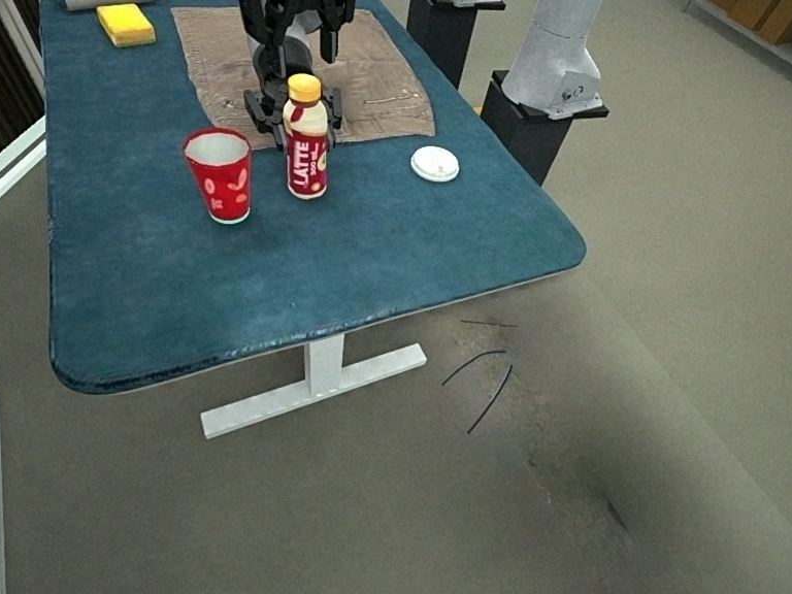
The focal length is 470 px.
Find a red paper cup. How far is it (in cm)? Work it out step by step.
Location: (221, 190)
Edges: (208, 129), (246, 216)
Size in the image = √((246 - 208)² + (216 - 129)²) = 95 px
Real size ≈ 11.7 cm
Depth = focal length · real size / size in the image = 470 · 11.7 / 95 = 57.9 cm
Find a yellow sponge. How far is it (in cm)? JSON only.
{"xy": [123, 30], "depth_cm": 82.6}
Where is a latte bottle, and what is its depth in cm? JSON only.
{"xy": [300, 139], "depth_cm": 60.7}
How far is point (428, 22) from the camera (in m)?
1.231
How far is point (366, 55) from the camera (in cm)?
96.3
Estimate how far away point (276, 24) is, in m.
0.490
